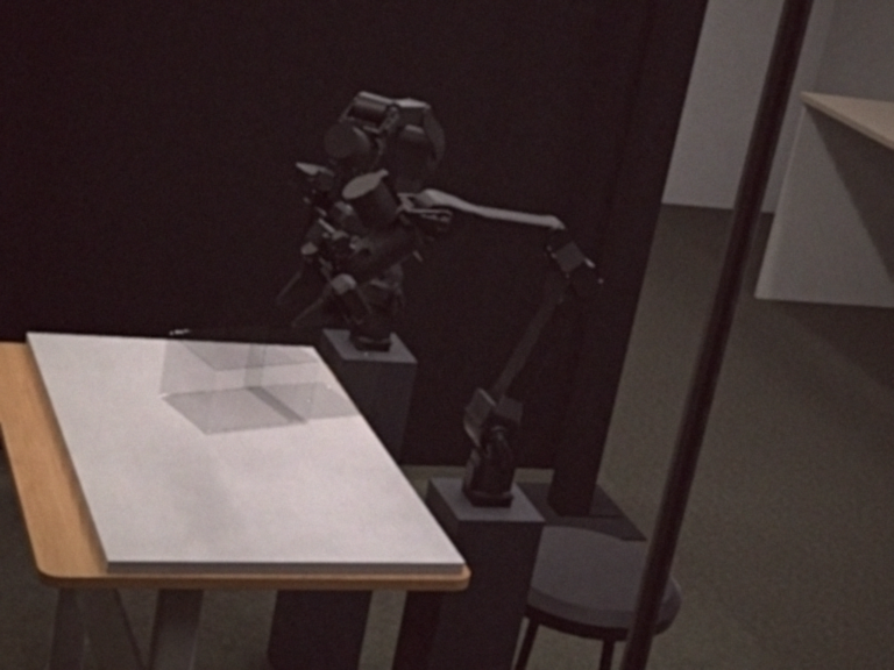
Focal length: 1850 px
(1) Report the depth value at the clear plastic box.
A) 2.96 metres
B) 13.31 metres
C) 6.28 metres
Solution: A
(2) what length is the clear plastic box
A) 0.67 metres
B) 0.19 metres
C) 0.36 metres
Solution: C
